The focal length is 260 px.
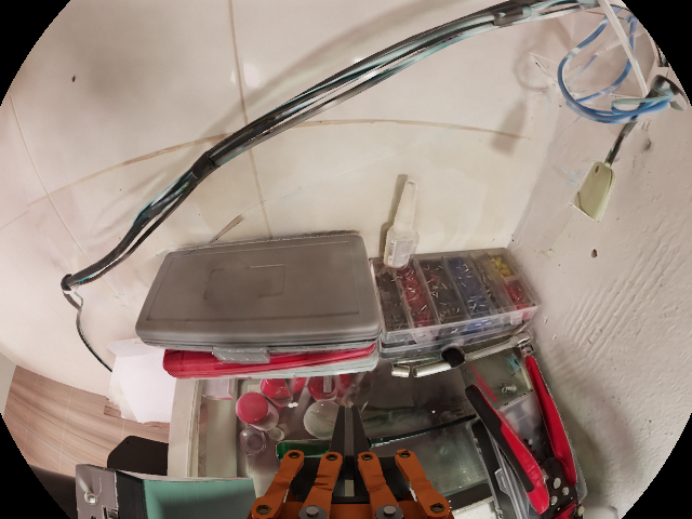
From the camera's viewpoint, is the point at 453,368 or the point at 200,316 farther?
the point at 453,368

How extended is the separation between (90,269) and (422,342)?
1.172ft

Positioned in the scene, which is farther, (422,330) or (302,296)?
(422,330)

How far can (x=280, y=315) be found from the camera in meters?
0.202

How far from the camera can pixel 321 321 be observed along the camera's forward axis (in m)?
0.198

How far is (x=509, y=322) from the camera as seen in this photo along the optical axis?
10.71 inches

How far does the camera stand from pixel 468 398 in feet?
0.640

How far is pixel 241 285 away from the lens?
0.733 ft

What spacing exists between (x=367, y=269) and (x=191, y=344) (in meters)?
0.174

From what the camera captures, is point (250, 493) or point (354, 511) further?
point (250, 493)

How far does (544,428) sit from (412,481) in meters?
0.198

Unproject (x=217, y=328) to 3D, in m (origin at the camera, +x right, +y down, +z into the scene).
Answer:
(-0.106, 0.057, 0.192)

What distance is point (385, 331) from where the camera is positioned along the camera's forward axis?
248 mm

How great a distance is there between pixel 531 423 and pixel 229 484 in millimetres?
278

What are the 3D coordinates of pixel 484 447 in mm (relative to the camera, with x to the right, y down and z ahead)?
(138, 187, 186)

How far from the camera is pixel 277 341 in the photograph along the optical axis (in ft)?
0.636

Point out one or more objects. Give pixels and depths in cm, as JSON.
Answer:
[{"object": "hanging plug", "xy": [597, 183], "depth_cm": 10.3}, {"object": "red wire stripper", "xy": [548, 474], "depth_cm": 12.1}, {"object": "grey tool case", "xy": [228, 308], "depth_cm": 20.6}, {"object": "organizer box", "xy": [425, 294], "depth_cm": 27.4}]

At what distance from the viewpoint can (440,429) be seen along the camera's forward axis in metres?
0.218
